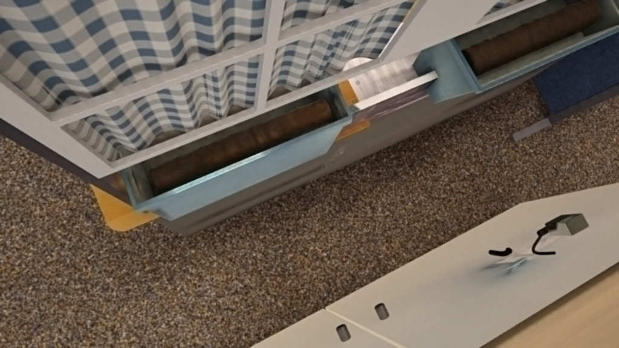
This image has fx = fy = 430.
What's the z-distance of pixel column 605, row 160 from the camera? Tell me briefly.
Depth: 52 in.
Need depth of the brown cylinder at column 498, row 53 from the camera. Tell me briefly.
I'd estimate 20 in.
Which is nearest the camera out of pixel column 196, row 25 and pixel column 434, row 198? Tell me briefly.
Pixel column 196, row 25 sits closer.
